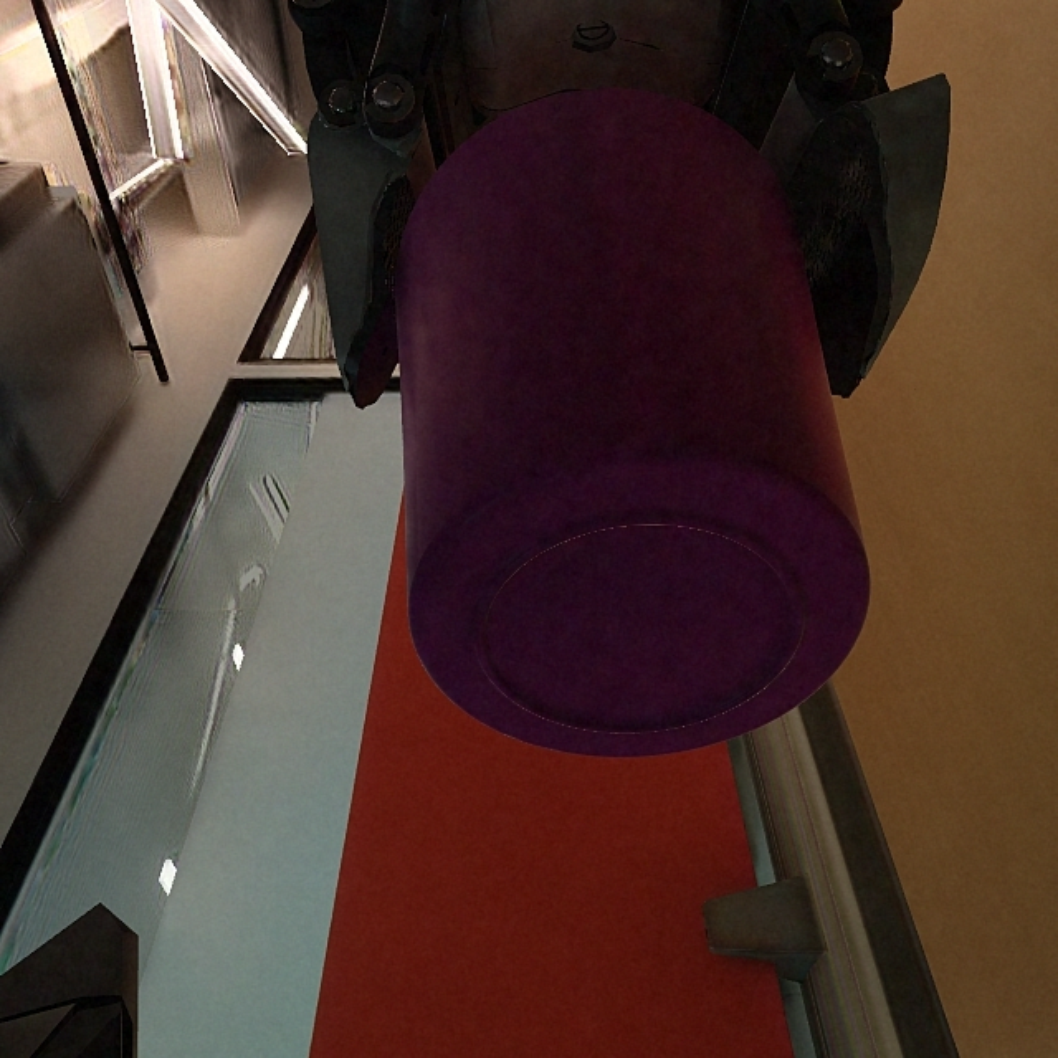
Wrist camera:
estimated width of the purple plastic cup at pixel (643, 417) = 5.3 cm
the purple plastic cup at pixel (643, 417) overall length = 9.8 cm
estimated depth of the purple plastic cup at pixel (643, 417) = 8.3 cm
